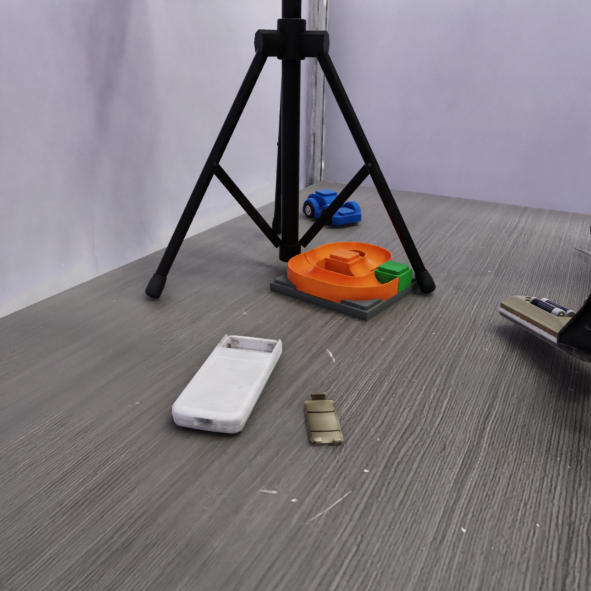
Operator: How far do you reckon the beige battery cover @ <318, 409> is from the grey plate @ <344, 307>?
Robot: 7.2 inches.
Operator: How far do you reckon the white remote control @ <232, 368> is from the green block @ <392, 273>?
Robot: 9.6 inches.
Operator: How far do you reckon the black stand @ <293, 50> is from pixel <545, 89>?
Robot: 23.7 inches.
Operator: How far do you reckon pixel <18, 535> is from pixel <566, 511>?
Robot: 12.8 inches.
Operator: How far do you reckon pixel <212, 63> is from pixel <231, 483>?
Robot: 27.7 inches.
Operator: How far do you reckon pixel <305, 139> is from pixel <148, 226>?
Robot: 20.0 inches.
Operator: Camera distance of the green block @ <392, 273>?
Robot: 25.8 inches.
